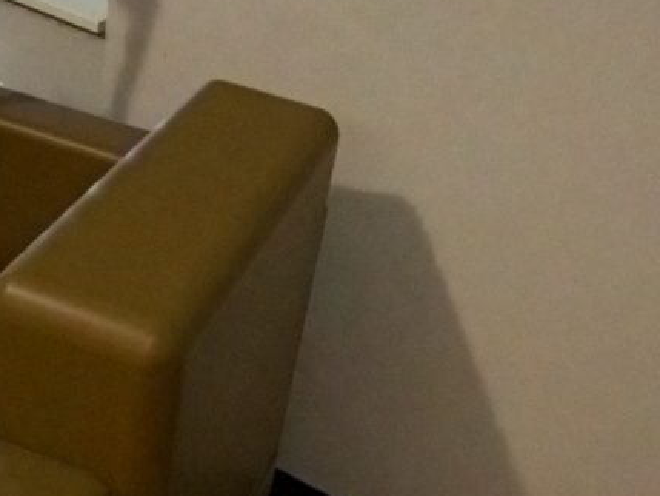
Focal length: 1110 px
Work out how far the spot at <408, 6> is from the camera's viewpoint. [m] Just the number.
1.40
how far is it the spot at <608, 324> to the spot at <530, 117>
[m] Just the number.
0.28
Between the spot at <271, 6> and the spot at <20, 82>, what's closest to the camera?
spot at <271, 6>
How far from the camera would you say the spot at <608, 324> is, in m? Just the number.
1.43
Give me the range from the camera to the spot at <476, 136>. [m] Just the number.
1.42
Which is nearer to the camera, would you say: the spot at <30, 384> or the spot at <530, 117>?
spot at <30, 384>
